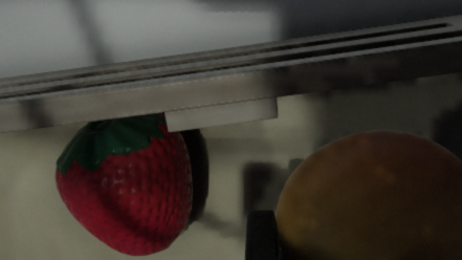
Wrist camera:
Query: Are you pointing at the red toy strawberry closely enough that the miss is under 30 millimetres? Reply YES or NO.
Result: NO.
Query: Along the viewing direction, how far away is the red toy strawberry?
Result: Approximately 183 millimetres.
